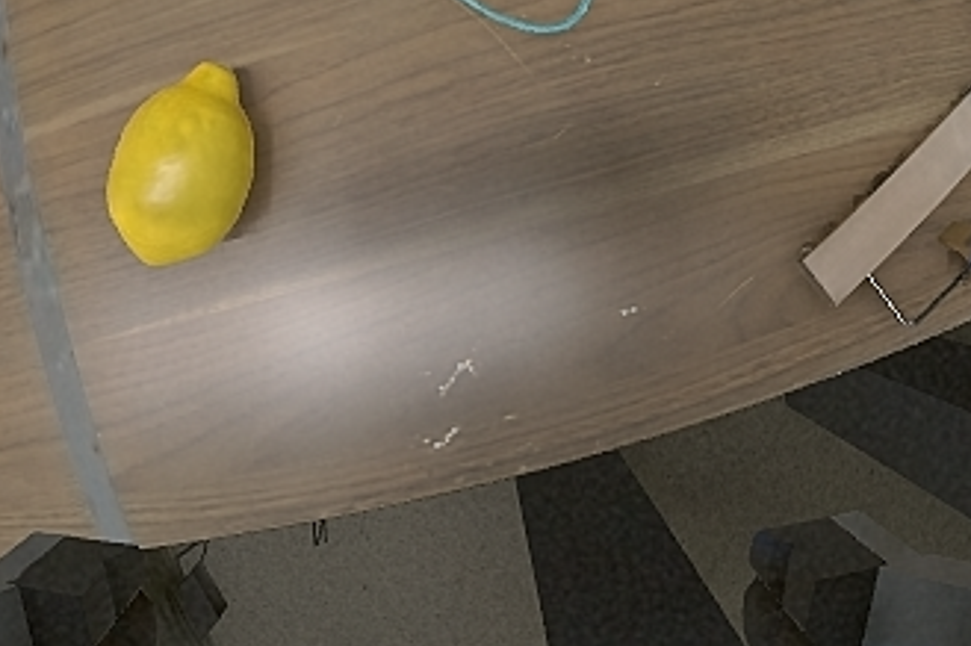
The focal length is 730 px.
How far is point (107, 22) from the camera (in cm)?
32.1
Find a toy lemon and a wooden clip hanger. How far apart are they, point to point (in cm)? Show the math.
Toy lemon: at (184, 196), depth: about 26.6 cm
Wooden clip hanger: at (925, 190), depth: about 28.9 cm
Difference across the image: about 33.1 cm
Depth difference = 28.9 - 26.6 = 2.3 cm
Straight-line distance = sqrt(difference across the image^2 + depth difference^2) = sqrt(33.1^2 + 2.3^2) = 33.2 cm
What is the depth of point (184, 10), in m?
0.319
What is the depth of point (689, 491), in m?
1.184
